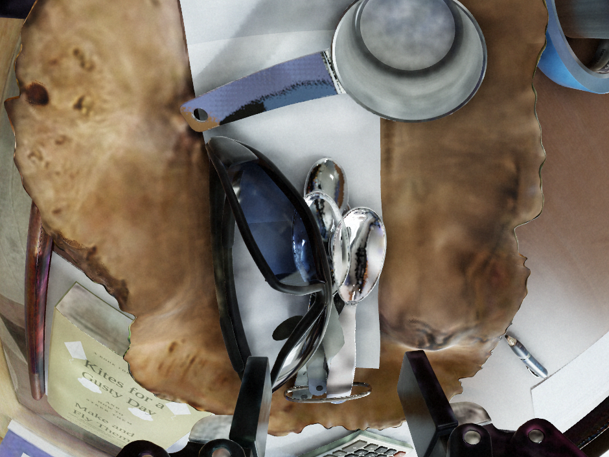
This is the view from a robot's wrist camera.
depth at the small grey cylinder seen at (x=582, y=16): 3.7 inches
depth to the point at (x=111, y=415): 9.0 inches
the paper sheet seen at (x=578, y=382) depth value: 11.9 inches
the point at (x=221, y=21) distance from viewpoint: 4.0 inches
